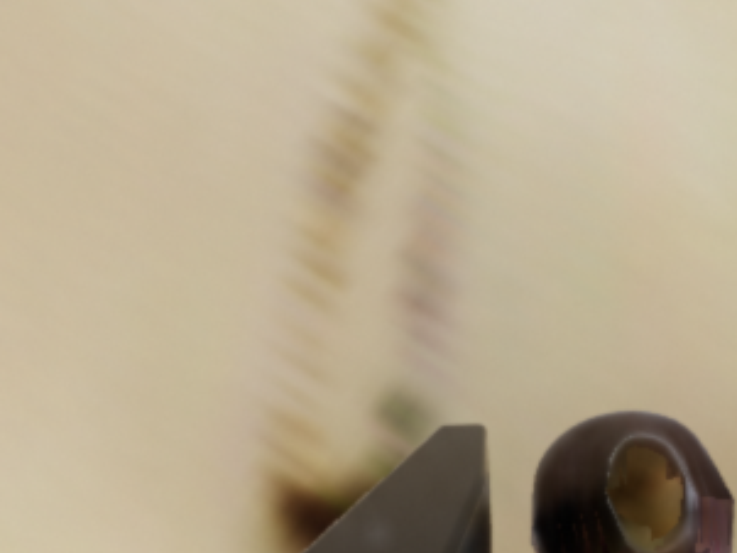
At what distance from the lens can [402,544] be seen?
0.270 feet

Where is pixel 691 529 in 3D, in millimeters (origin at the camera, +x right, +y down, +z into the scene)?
(24, 19, 92)

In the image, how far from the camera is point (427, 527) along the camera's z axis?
0.085 meters

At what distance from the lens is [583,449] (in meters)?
0.103

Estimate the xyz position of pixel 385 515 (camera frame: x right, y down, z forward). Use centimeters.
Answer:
(0.1, 1.7, 8.8)

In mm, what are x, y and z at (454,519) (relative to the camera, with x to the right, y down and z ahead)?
(6, 17, 86)

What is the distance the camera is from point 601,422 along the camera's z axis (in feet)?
0.345

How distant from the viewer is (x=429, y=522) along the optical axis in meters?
0.086

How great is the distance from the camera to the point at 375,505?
90 mm

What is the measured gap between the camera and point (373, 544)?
8.3cm

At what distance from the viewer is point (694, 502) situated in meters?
0.094

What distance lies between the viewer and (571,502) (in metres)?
0.101
